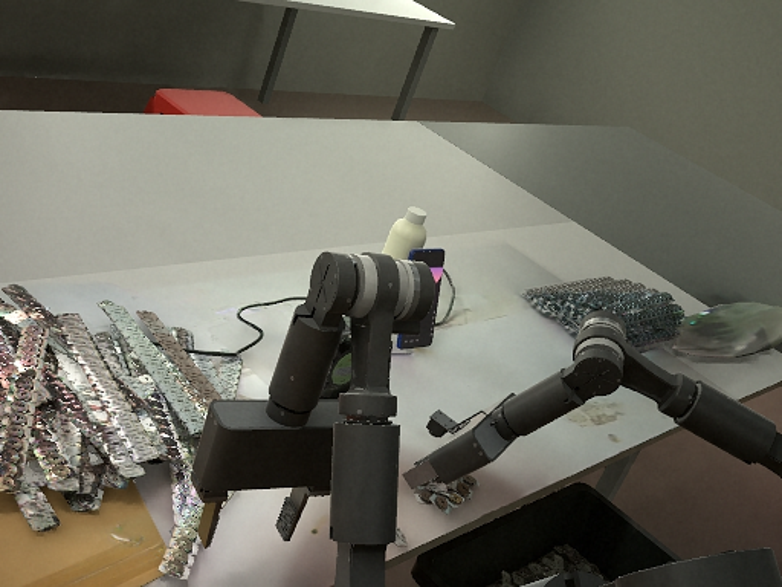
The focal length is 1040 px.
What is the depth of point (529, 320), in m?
1.947
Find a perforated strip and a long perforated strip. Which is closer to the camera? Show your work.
Perforated strip: at (16, 434), depth ≈ 109.2 cm
Long perforated strip: at (153, 364), depth ≈ 129.9 cm
Depths: 109.2 < 129.9
Closer: perforated strip
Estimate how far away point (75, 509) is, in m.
1.089
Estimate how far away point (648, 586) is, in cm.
58.7
